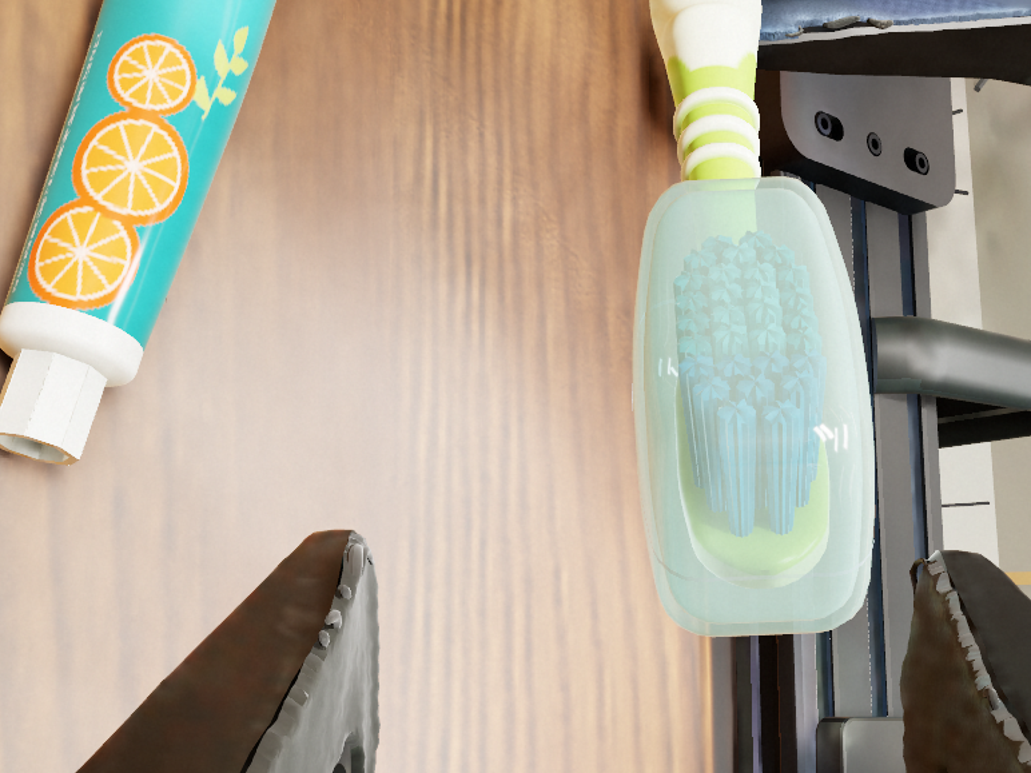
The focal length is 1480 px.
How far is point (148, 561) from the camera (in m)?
0.241
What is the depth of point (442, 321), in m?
0.292
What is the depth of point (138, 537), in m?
0.240
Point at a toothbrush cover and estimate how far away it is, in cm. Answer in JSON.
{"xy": [751, 319], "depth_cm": 10.9}
